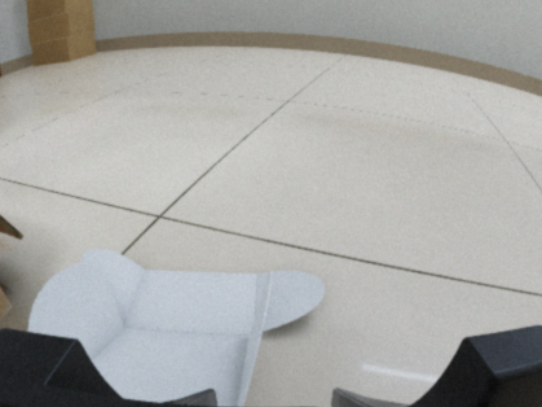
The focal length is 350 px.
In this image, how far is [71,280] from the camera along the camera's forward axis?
225mm

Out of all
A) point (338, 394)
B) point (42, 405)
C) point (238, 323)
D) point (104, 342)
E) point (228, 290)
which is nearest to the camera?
point (42, 405)

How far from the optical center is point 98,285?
0.262 meters

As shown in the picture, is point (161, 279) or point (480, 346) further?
point (161, 279)

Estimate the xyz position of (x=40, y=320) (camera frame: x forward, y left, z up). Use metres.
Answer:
(0.177, 0.143, -0.069)

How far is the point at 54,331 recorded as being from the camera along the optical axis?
0.188 meters

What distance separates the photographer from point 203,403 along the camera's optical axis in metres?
0.117

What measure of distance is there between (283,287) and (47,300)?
209 mm

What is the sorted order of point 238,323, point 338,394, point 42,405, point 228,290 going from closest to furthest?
point 42,405 → point 338,394 → point 238,323 → point 228,290

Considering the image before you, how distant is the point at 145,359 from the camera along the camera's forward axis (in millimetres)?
229

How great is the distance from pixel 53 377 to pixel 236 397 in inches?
6.83

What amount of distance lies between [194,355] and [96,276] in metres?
0.104

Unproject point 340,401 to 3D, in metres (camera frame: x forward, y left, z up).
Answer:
(0.122, -0.027, -0.078)

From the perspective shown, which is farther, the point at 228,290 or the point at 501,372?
the point at 228,290

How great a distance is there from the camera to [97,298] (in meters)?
0.254

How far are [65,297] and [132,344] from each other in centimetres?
7.2

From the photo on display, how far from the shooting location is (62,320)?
200 millimetres

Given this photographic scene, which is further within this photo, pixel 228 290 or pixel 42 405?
pixel 228 290

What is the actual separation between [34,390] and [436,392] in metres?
0.066

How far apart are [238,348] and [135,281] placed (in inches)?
5.42

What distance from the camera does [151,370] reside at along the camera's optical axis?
214 mm

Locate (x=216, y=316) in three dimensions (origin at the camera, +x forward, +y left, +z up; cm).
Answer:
(30.5, 5.0, -10.2)

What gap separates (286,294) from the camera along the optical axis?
0.317 metres
